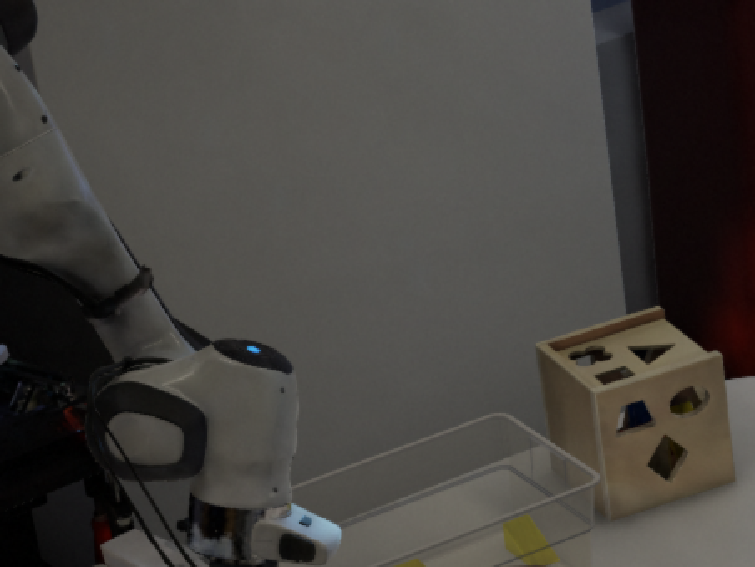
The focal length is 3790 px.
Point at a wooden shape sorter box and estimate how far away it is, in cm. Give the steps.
Position in the image: (577, 425)
Edge pixels: (611, 319), (667, 503)
Size in the image = √((667 - 611)² + (503 - 319)²) = 192 px
Actual size ≈ 19.9 cm
Distance from the camera = focal length × actual size / size in the image = 3790 × 19.9 / 192 = 392.8 cm
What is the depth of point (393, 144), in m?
4.976
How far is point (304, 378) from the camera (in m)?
5.006
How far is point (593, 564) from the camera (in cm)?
365.2
